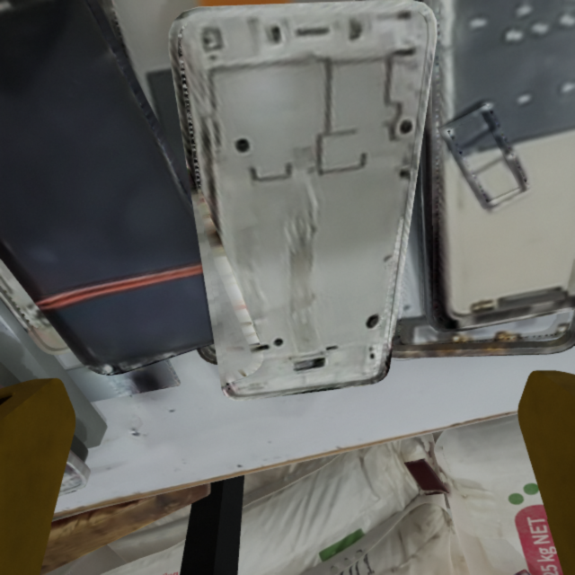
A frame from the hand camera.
Compared with the fingertips, the spot at pixel 145,374 sits off to the side by 70 mm to the left.
The approach-axis offset between the TCP and the spot at pixel 484,331 is 83 mm.
For the fingertips to be even with the spot at pixel 145,374, the arm must advance 89 mm.
Compared with the fingertips, the spot at pixel 48,214 sits off to the side by 81 mm to the left.
Measured from the camera, the spot at pixel 48,214 is 149 mm away.
